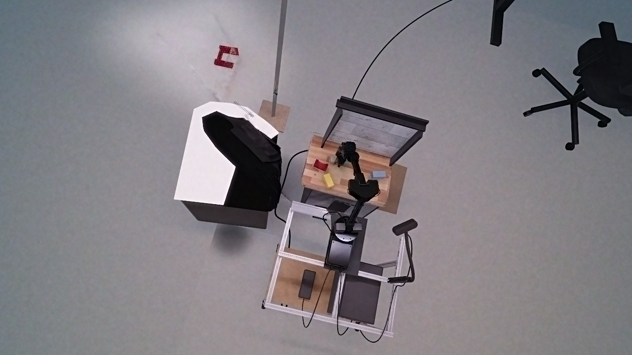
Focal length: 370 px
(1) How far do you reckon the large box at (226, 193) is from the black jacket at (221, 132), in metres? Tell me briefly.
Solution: approx 0.29 m
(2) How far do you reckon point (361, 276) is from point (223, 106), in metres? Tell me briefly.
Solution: approx 1.01 m
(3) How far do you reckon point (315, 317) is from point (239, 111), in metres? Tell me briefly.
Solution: approx 0.99 m
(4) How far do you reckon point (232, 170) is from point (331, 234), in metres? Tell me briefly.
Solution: approx 0.53 m
